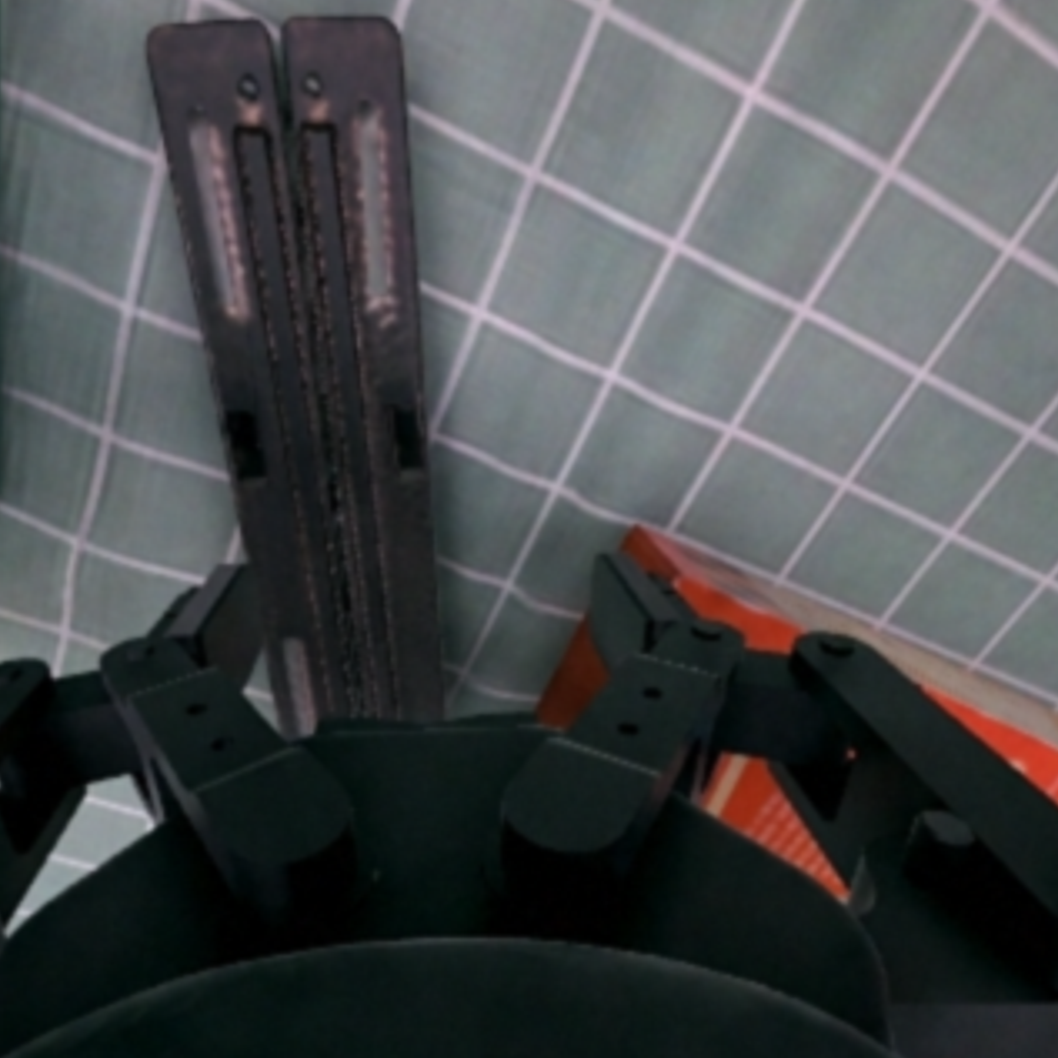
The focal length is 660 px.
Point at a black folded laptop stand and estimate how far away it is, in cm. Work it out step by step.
Location: (282, 488)
Endpoints: (210, 384), (423, 358)
Size in the image = √((423 - 210)² + (384 - 358)²) = 215 px
True size ≈ 6.1 cm
Depth = focal length · true size / size in the image = 660 · 6.1 / 215 = 18.7 cm
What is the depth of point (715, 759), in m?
0.110
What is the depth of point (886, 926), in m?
0.067
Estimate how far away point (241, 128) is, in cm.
16.4
